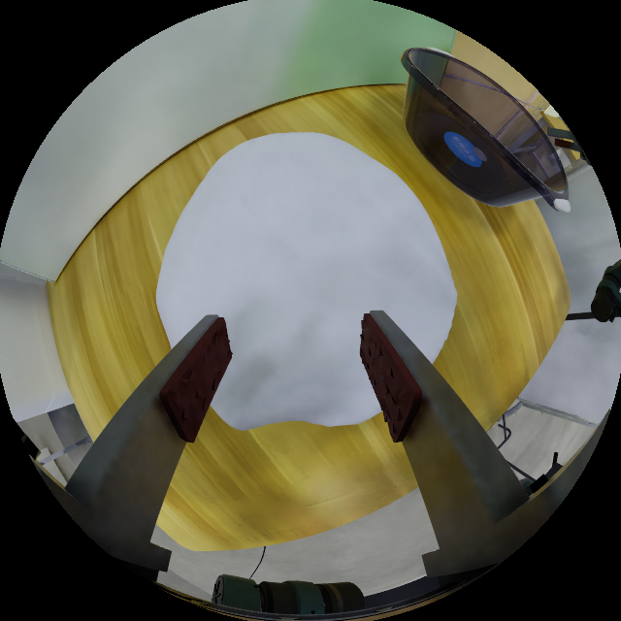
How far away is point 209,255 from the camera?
0.526 ft

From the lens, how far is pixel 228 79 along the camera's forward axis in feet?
0.629

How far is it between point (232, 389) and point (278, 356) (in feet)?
0.131

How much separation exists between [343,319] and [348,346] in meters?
0.021

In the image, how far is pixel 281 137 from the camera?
0.593 ft

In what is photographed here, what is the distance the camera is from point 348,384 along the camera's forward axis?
15.8 cm

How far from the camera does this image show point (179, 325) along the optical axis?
5.79 inches

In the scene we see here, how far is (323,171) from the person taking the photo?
17.0cm

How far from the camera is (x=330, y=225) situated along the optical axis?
171mm

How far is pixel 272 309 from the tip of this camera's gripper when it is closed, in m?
0.089

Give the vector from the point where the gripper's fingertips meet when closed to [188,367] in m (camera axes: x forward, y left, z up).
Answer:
(-0.030, 0.023, -0.004)

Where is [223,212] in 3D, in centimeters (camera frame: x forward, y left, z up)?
(16.6, 7.5, 8.5)

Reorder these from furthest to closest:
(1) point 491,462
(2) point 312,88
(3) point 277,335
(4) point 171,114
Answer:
(2) point 312,88 > (4) point 171,114 > (3) point 277,335 > (1) point 491,462

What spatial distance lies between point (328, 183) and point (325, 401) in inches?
7.12

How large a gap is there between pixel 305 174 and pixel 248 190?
0.052m

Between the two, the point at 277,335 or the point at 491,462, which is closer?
the point at 491,462

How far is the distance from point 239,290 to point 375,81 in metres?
0.564

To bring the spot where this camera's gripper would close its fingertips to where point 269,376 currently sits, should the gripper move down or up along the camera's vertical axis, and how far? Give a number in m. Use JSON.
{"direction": "down", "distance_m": 0.036}

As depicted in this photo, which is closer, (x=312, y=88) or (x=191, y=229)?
(x=191, y=229)

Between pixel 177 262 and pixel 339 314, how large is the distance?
0.143 metres

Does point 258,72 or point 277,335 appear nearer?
point 277,335

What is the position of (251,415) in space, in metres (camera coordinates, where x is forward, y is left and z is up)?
(0.135, 0.040, -0.073)

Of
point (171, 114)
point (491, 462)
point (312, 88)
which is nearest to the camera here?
point (491, 462)

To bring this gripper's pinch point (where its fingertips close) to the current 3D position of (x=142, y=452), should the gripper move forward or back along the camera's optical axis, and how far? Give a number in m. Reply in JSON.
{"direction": "back", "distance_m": 0.050}

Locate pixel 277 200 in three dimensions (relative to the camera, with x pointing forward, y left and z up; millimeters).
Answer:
(171, 29, 95)

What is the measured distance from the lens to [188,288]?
152 millimetres

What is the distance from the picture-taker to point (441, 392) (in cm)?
3.3
